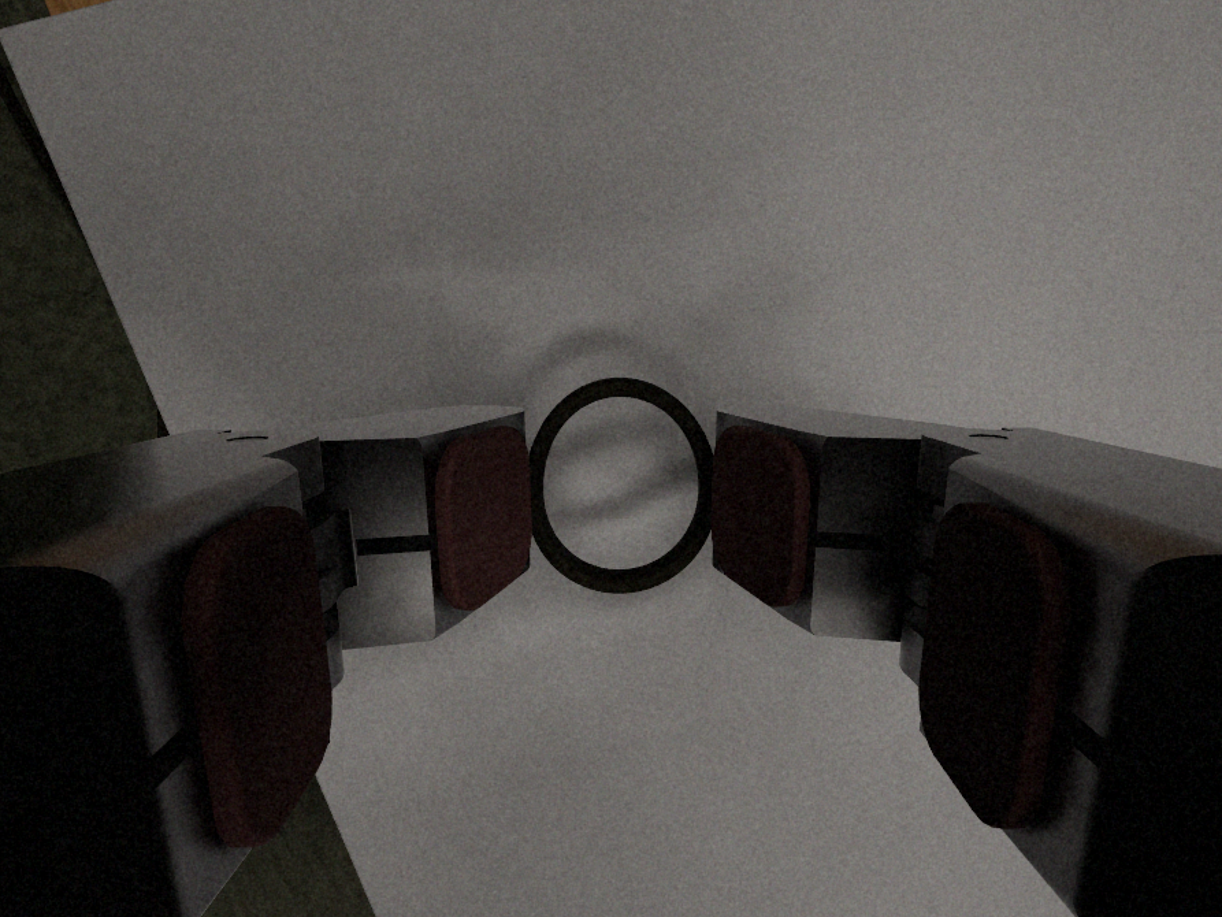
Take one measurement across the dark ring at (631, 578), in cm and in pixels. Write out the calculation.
True size ≈ 4.7 cm
Edge pixels: (621, 378), (621, 593)
Size in the image = 593 − 378 = 215 px
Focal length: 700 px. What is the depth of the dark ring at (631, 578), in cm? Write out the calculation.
Distance = focal length × true size / size in the image = 700 × 4.7 / 215 = 15.3 cm
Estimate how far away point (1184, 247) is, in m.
0.175
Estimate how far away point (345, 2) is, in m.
0.152
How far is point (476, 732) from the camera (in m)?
0.196
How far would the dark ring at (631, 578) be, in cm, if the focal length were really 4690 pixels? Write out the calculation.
Distance = focal length × true size / size in the image = 4690 × 4.7 / 215 = 102.5 cm
